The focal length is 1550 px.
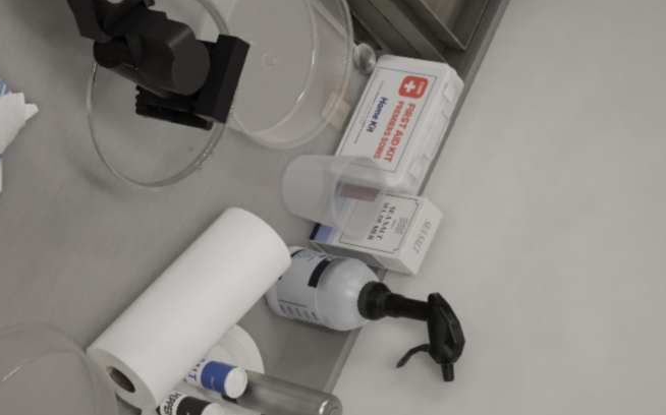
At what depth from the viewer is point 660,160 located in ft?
6.78

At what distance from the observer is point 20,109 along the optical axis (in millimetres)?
1804

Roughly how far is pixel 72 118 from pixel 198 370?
0.39m

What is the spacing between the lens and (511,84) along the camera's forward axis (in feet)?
7.46

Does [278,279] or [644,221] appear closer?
[644,221]

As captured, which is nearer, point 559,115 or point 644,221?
point 644,221

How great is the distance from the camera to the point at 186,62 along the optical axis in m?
1.58

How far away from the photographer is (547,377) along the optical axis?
6.544ft

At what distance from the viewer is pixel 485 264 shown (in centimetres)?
213.8

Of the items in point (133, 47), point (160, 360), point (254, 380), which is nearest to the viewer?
point (133, 47)

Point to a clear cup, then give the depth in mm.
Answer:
[350, 191], 2217 mm

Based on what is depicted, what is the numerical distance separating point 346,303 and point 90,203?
0.39 metres

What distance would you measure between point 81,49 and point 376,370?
0.62 metres

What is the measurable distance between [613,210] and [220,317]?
21.35 inches

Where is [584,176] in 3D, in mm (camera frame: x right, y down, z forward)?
(343, -42, 2120)

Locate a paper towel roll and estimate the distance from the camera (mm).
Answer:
(230, 263), 2004 mm

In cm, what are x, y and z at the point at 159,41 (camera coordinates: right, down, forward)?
(-17.5, -16.8, 156.4)

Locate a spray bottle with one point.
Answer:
(344, 293)

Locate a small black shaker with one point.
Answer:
[176,404]

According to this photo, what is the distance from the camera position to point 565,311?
2029 millimetres

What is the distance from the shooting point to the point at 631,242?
2.03 meters
